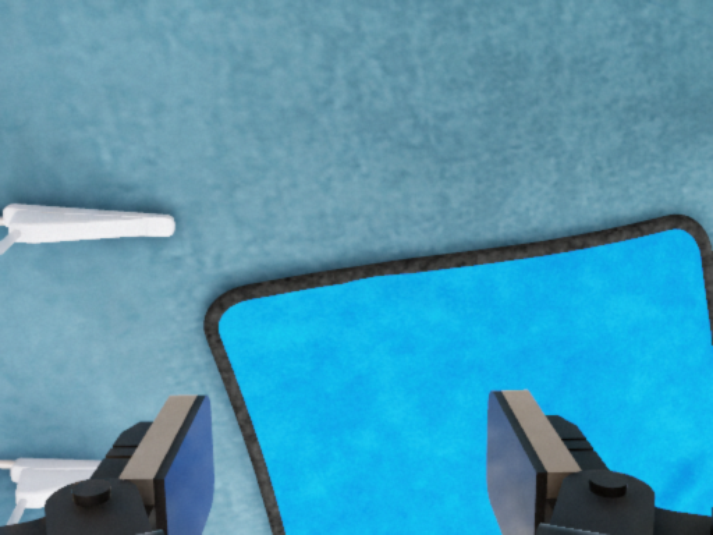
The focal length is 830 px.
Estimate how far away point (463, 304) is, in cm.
44.5
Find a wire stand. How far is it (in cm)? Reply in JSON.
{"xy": [64, 222], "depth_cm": 39.0}
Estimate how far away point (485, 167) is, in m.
0.429
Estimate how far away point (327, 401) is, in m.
0.456
